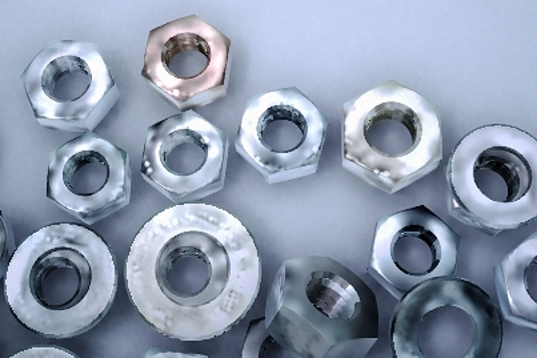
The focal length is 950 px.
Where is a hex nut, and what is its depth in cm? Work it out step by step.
Position in the image: (169, 88)
Endpoints: (144, 56), (230, 70)
Span in the image = sqrt((230 - 144)^2 + (70 - 56)^2) = 87 px
Physical span ≈ 1.4 cm
Distance from the camera = focal length * physical span / span in the image = 950 * 1.4 / 87 = 15.3 cm
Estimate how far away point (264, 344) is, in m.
0.138
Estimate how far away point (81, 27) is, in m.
0.165
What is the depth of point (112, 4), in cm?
16.6
